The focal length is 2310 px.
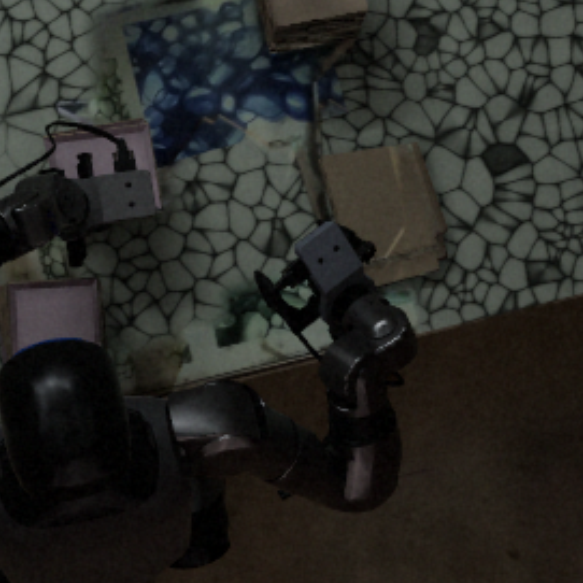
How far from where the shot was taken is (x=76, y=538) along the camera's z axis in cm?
219.9

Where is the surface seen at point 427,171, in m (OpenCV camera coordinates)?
(0.151, -0.134, 2.589)

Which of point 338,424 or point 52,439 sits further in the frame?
point 338,424

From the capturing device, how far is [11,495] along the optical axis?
216.5 cm

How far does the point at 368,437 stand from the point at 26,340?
407 millimetres

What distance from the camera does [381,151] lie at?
2582 millimetres

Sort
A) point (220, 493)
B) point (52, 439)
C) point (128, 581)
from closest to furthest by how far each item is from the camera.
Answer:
point (52, 439)
point (128, 581)
point (220, 493)

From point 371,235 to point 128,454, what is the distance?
61.7 cm

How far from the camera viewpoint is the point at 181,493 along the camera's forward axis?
2.20 m

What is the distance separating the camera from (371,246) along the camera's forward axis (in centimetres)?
235.7

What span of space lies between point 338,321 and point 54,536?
36.4 centimetres

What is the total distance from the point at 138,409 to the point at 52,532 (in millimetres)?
141

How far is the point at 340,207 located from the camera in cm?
256.7

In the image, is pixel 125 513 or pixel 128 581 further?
pixel 128 581

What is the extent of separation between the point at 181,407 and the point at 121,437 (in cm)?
20.6

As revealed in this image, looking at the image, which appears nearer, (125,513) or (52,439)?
(52,439)

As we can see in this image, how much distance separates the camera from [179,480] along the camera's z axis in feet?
7.20

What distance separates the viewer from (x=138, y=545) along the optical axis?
2.27 m

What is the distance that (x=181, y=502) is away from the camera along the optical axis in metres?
2.21

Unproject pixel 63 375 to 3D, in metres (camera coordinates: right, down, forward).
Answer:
(-0.198, 0.073, 2.013)

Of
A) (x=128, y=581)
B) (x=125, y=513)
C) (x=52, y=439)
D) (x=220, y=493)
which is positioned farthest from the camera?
(x=220, y=493)

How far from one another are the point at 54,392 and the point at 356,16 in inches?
27.97

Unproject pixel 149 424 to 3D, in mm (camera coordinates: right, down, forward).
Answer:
(-135, 126, 2199)
